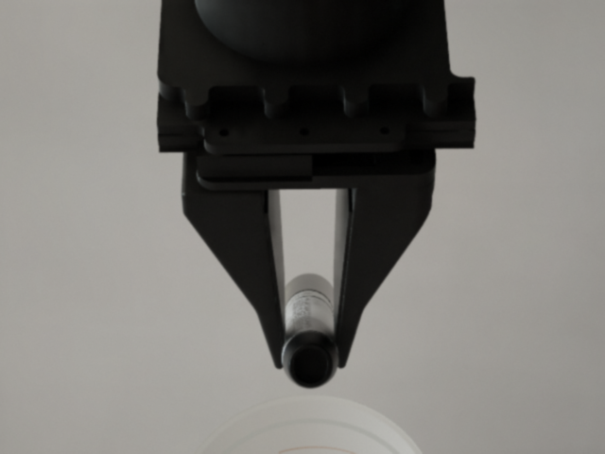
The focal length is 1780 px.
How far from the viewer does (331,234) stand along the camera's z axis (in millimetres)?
804

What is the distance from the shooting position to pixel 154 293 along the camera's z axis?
0.79 metres

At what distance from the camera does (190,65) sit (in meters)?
0.45

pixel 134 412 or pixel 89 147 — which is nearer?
pixel 134 412

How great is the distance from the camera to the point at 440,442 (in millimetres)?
743

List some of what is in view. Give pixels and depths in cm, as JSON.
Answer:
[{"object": "marker", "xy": [305, 316], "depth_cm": 52.4}]

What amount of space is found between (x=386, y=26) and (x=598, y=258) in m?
0.36

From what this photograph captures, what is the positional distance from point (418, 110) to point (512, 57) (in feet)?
1.36

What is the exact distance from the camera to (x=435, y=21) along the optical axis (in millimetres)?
460

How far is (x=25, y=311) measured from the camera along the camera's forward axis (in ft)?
2.60

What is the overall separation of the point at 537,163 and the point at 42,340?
23.9cm

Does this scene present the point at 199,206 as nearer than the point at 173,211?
Yes

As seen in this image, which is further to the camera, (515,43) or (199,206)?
(515,43)

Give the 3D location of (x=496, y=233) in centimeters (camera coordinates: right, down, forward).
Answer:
(8.7, 0.3, 79.8)

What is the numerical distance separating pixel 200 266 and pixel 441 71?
365 millimetres

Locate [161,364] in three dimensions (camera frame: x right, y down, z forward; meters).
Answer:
(-0.061, 0.060, 0.773)

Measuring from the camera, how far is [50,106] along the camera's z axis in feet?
2.81

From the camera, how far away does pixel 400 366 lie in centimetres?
76.4
